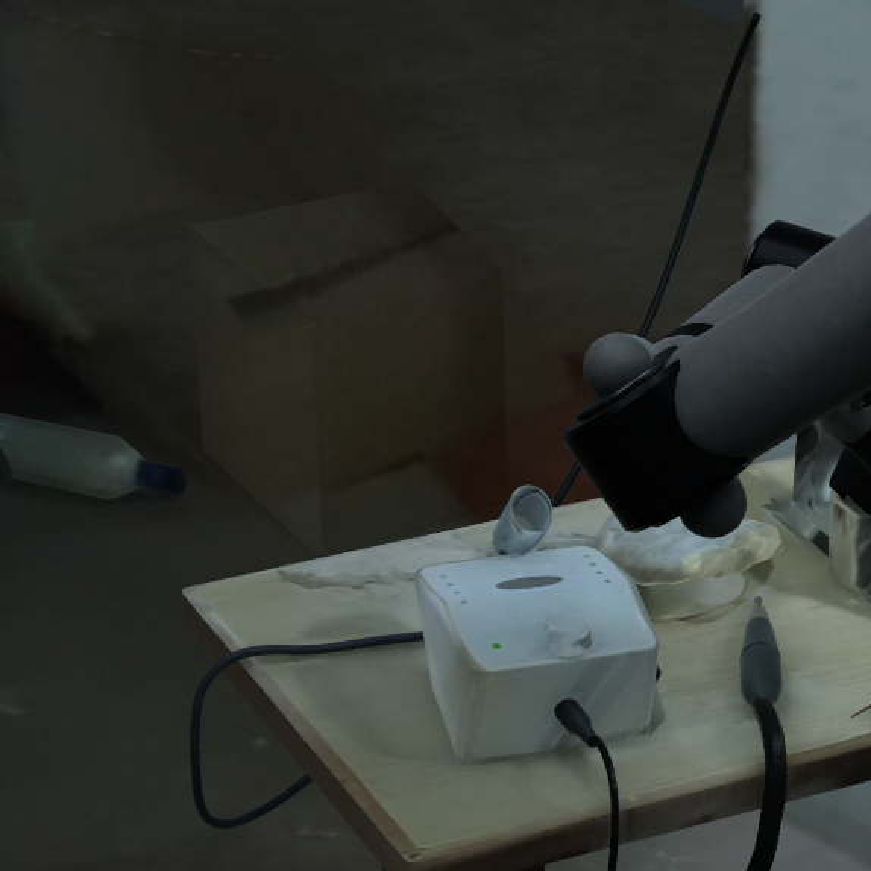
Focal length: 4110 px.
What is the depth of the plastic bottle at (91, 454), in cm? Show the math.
Actual span: about 6.5 cm
Endpoints: (84, 494), (96, 432)
Span in pixels = sqrt((96 - 84)^2 + (494 - 432)^2) = 63 px
Depth = focal length * actual span / span in pixels = 4110 * 6.5 / 63 = 424.0 cm
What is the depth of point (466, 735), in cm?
254.5
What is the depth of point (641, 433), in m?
2.047
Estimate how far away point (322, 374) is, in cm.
407.1
